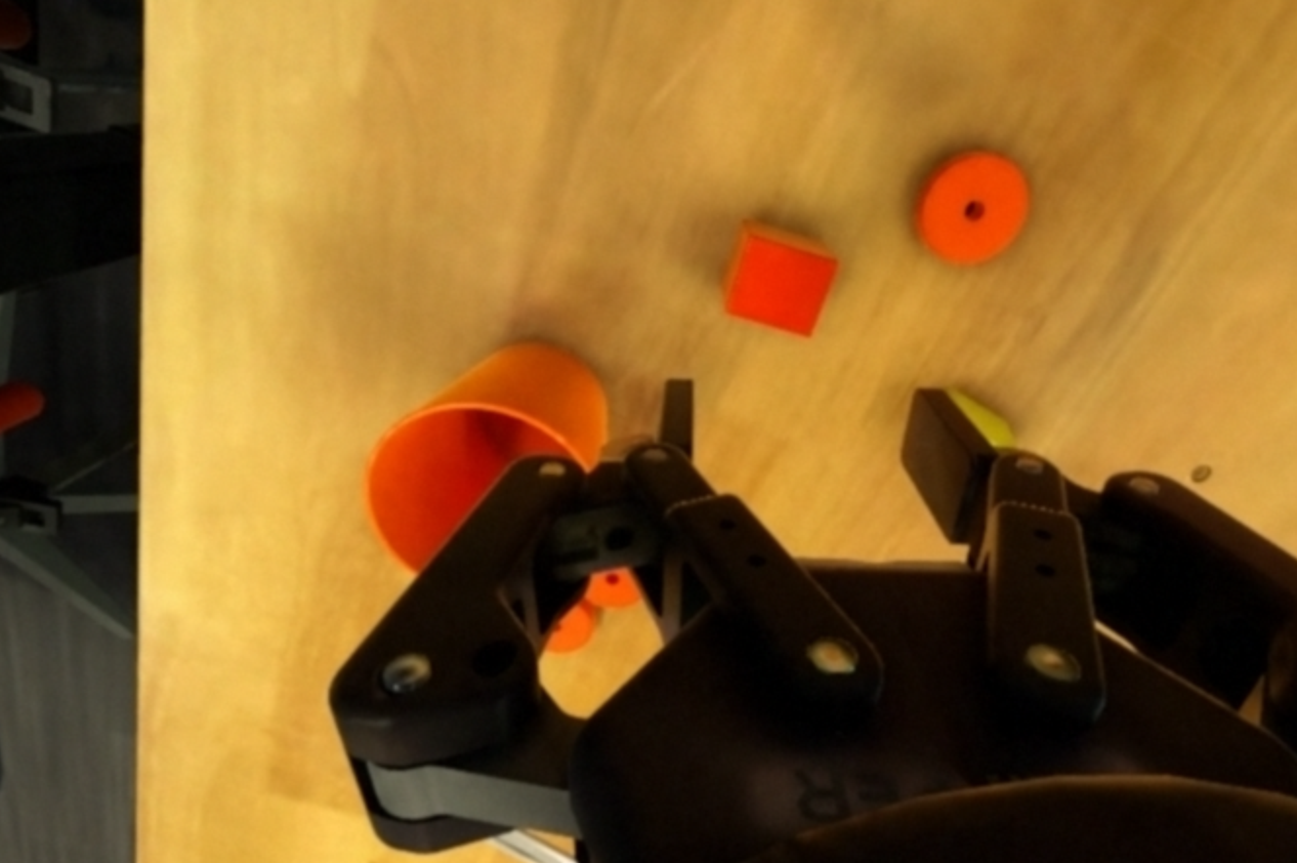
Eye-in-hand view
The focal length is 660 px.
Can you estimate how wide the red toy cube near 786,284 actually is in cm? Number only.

3.8

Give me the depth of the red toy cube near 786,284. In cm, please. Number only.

22.8

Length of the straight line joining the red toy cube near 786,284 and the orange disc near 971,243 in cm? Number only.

7.4

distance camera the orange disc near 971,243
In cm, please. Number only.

24.2

